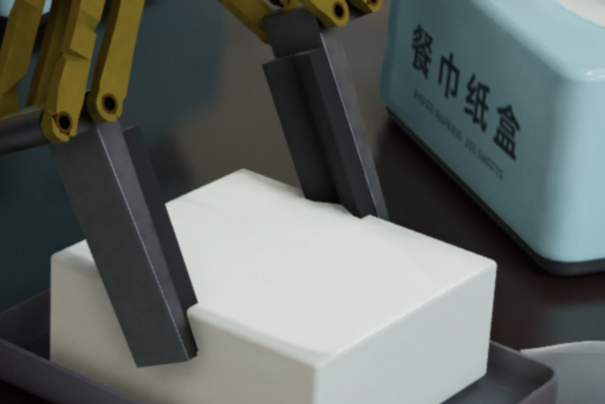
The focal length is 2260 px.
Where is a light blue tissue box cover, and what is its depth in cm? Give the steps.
Location: (551, 100)
Endpoints: (603, 26), (603, 258)
Span in pixels = 258 − 26 = 232 px
Actual span ≈ 8.1 cm
Depth = focal length × actual span / span in pixels = 2260 × 8.1 / 232 = 78.9 cm
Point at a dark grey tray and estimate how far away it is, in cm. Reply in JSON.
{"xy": [501, 396], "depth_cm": 71.2}
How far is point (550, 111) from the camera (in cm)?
77.0
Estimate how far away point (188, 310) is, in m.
0.65
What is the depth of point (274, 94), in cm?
71.8
